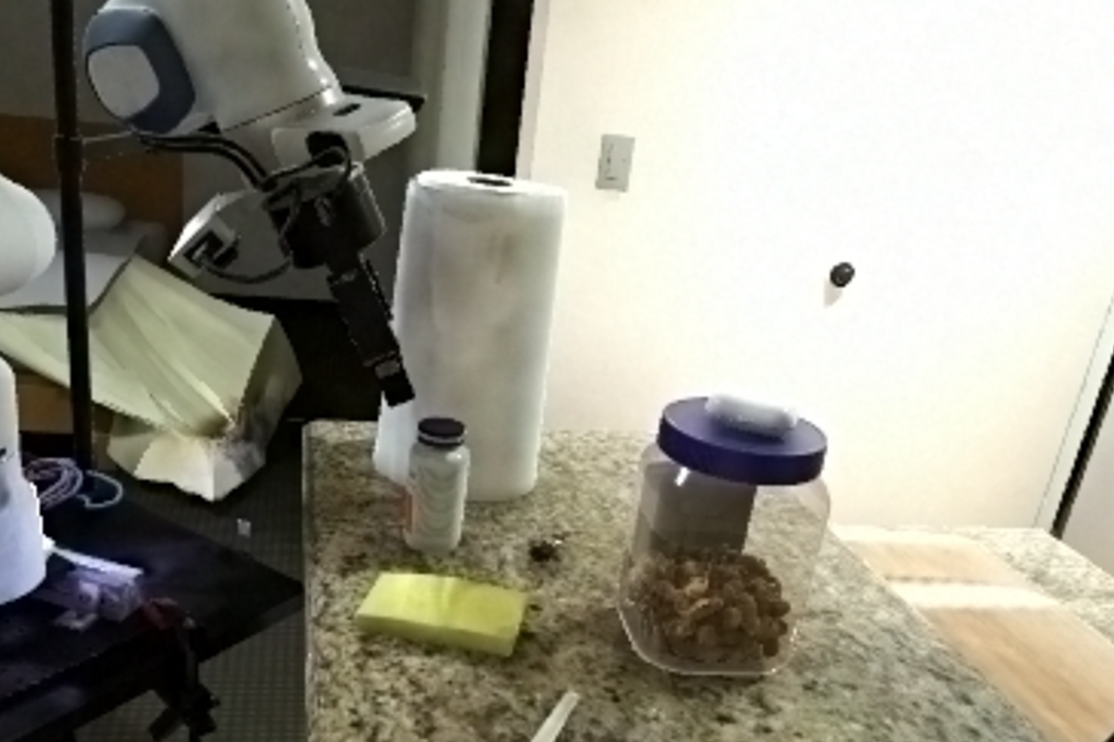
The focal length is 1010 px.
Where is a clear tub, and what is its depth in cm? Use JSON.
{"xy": [694, 566], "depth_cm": 66.4}
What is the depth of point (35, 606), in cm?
107.6
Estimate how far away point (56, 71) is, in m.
1.149
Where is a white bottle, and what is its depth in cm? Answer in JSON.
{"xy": [441, 487], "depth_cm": 80.6}
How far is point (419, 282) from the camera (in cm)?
86.3
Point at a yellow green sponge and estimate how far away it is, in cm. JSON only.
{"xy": [392, 612], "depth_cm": 70.9}
